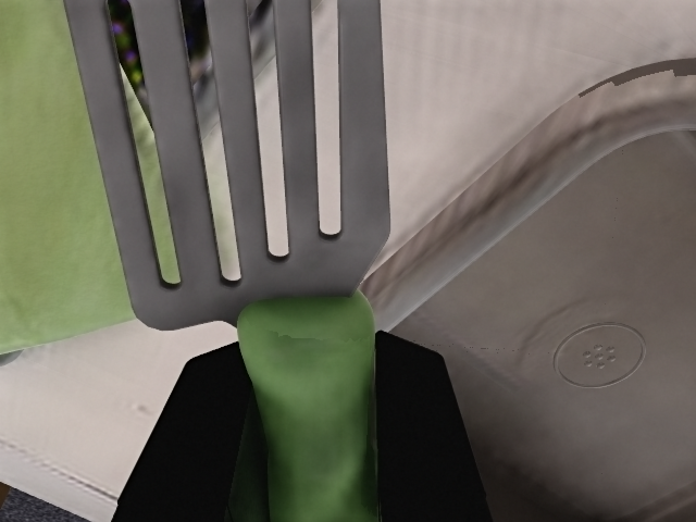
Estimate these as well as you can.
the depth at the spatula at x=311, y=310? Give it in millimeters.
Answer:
82 millimeters.
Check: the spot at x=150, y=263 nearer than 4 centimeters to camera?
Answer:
No.
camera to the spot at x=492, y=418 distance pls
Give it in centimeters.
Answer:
27.4 centimeters.
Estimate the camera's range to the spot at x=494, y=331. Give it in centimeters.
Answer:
24.6 centimeters.
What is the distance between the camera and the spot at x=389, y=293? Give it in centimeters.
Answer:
15.4 centimeters.
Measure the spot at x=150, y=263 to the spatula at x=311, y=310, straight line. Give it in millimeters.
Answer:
20 millimeters.
